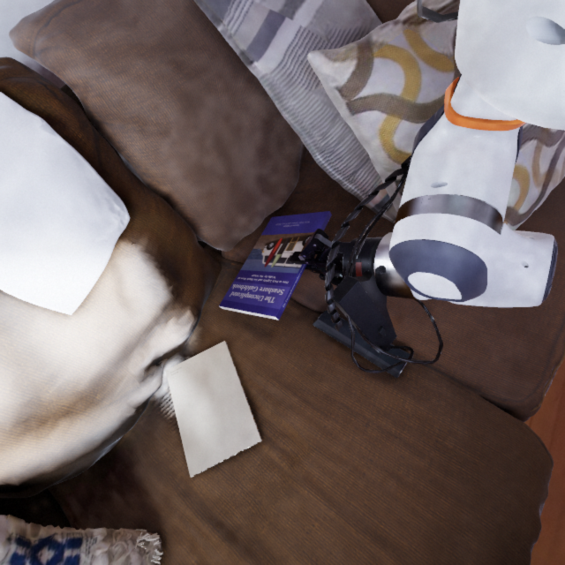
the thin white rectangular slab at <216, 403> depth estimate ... 556 mm.
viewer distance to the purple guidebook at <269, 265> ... 607 mm.
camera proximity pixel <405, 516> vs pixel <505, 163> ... Pixel <505, 163>.
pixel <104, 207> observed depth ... 456 mm.
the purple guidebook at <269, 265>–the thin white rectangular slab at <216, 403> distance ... 260 mm.
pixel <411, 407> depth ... 502 mm.
